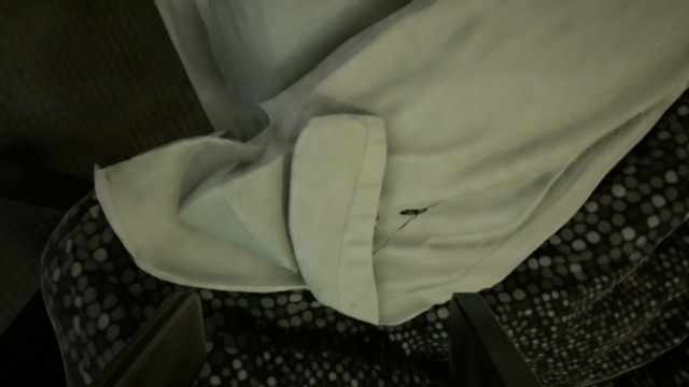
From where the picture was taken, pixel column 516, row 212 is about 22.3 centimeters away.
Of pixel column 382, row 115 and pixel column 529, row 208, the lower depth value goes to pixel column 382, row 115.
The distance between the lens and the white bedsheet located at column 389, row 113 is 19.0 centimeters.
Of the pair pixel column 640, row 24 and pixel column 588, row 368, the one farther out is pixel column 588, row 368.
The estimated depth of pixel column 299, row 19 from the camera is 20.8 centimeters.
